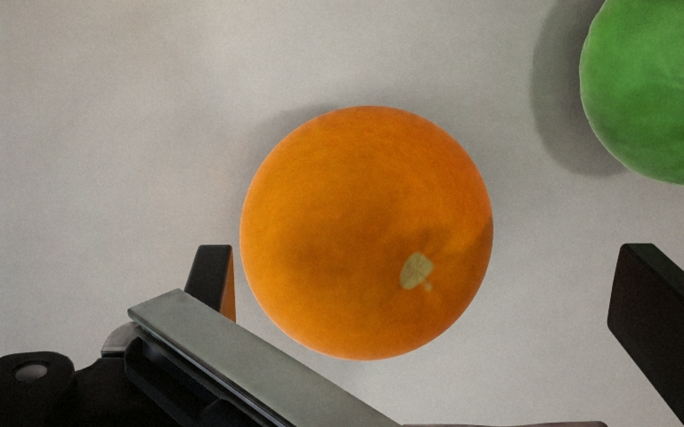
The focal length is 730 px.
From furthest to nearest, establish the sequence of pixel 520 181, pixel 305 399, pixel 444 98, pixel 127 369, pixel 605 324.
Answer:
pixel 605 324 → pixel 520 181 → pixel 444 98 → pixel 127 369 → pixel 305 399

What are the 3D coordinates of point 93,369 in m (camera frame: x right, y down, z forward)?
(-0.040, 0.025, 0.116)

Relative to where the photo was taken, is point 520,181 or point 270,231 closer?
point 270,231

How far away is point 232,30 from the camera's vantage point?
0.686 feet

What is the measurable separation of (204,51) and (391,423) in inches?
5.86

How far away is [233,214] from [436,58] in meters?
0.08

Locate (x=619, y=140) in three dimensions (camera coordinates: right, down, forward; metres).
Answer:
(0.090, -0.023, 0.235)

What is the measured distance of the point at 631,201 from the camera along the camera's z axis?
0.29 metres

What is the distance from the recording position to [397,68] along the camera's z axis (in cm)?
23.4

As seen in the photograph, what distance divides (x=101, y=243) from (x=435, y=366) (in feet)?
0.43

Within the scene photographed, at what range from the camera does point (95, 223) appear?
0.678ft

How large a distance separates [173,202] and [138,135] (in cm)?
2.2

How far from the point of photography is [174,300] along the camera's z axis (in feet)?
0.36

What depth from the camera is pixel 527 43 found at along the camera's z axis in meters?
0.25

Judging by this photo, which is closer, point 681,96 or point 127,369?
point 127,369

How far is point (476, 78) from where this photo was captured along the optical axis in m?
0.25

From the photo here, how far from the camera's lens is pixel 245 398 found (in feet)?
0.30
